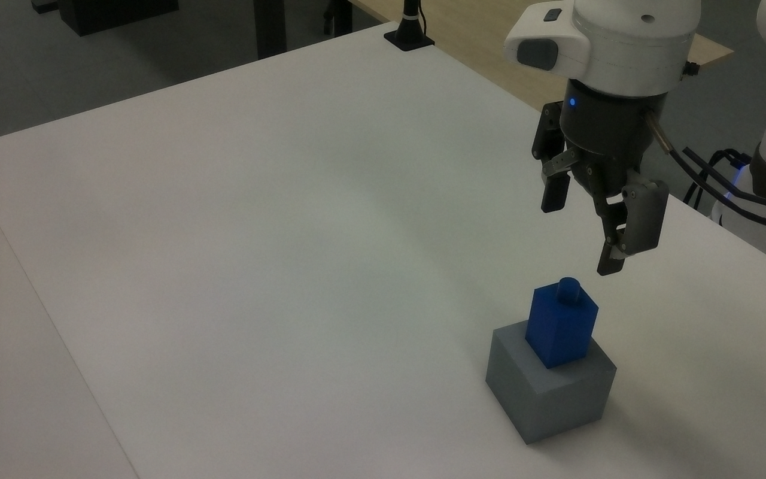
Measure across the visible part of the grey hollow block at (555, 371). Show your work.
True size ≈ 12.8 cm
Endpoints: (493, 393), (606, 354)
Apparent size = √((606 − 493)² + (393 − 354)²) = 120 px
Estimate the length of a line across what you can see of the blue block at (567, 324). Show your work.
True size ≈ 6.2 cm
Endpoints: (529, 317), (593, 330)
Apparent size = √((593 − 529)² + (330 − 317)²) = 65 px
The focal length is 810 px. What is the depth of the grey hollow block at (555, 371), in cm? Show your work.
Distance = focal length × true size / apparent size = 810 × 12.8 / 120 = 86.4 cm
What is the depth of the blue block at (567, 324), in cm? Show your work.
Distance = focal length × true size / apparent size = 810 × 6.2 / 65 = 77.3 cm
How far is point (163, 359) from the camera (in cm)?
89.9
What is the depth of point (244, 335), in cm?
92.9
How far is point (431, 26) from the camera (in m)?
1.68
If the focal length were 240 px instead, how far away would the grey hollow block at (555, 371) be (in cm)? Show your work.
Distance = focal length × true size / apparent size = 240 × 12.8 / 120 = 25.6 cm
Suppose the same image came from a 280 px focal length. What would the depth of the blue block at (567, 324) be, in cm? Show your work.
Distance = focal length × true size / apparent size = 280 × 6.2 / 65 = 26.7 cm
